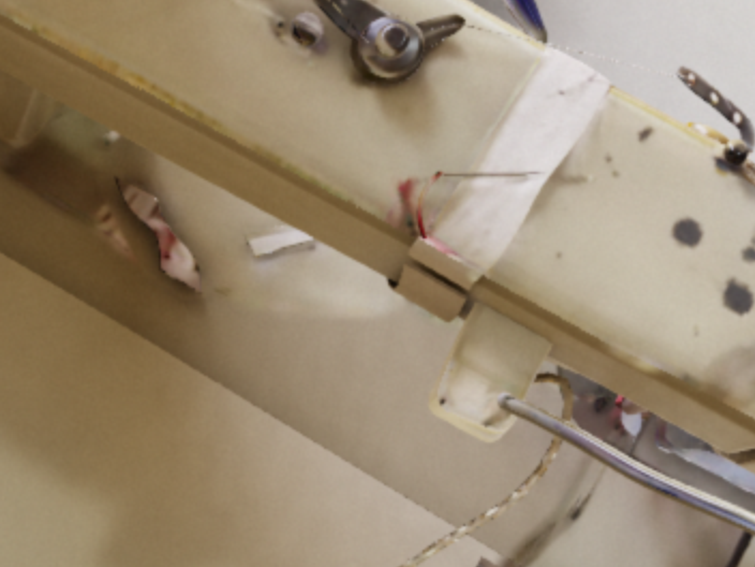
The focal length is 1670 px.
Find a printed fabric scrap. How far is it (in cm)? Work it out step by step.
Location: (174, 260)
Opposite edges: (123, 180), (196, 291)
Span in the image = sqrt((196 - 123)^2 + (291 - 180)^2) = 133 px
Real span: about 5.5 cm
Depth = focal length * real span / span in the image = 1670 * 5.5 / 133 = 69.1 cm
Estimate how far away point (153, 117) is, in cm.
51.0
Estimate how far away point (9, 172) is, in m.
0.708
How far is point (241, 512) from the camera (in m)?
0.671
